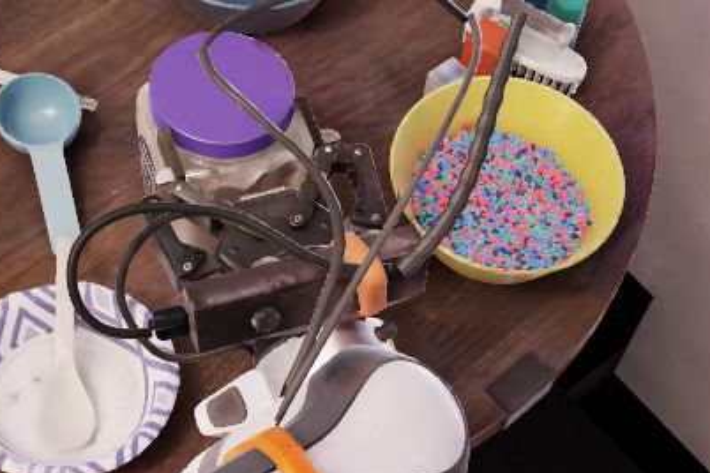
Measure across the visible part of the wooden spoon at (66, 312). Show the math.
Real span ≈ 14.7 cm
Opposite edges: (66, 236), (66, 450)
Span in pixels = 450 − 236 = 214 px
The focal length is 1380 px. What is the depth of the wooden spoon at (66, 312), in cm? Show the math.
Depth = focal length × real span ÷ span in pixels = 1380 × 14.7 ÷ 214 = 94.8 cm
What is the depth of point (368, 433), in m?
0.665
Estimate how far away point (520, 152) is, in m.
1.074
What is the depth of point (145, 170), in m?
0.969
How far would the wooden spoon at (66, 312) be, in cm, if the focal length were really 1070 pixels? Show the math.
Depth = focal length × real span ÷ span in pixels = 1070 × 14.7 ÷ 214 = 73.5 cm
